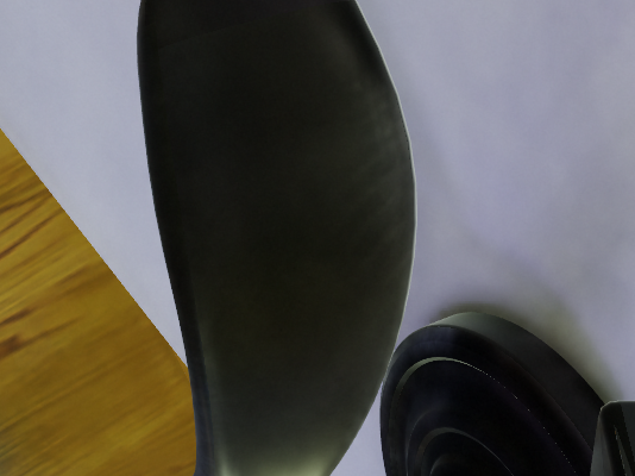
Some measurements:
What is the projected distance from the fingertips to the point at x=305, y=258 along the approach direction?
0.5 centimeters.
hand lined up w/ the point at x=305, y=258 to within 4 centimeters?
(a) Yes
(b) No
a
